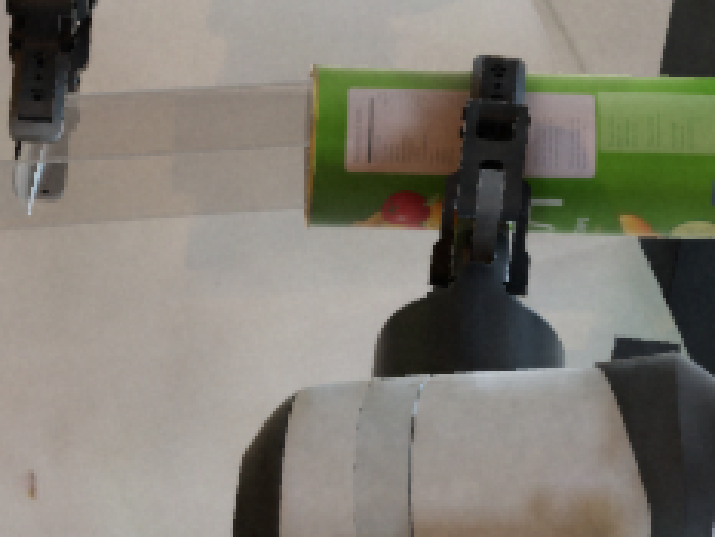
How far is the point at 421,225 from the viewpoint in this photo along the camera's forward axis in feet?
4.448

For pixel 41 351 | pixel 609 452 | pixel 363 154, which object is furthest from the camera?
pixel 41 351

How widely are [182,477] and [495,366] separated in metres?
0.246

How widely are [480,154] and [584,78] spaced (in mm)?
99

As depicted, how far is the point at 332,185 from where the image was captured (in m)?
1.336

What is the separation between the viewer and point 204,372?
4.888ft

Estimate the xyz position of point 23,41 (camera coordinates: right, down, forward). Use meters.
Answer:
(-0.137, -0.093, 1.344)

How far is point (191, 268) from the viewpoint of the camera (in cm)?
152.8

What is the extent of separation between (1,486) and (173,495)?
7.5cm

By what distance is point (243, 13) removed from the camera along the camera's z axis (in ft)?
5.365

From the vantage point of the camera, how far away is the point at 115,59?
5.282 ft

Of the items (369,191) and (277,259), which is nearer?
(369,191)

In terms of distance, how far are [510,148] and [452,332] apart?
3.05 inches

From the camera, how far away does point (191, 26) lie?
1.628m

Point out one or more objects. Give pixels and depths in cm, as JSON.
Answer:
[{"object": "clear container", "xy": [108, 133], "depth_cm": 134.0}]

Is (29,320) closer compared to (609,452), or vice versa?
(609,452)

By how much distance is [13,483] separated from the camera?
1.444 meters

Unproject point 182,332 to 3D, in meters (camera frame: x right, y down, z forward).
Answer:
(-0.080, 0.029, 1.504)
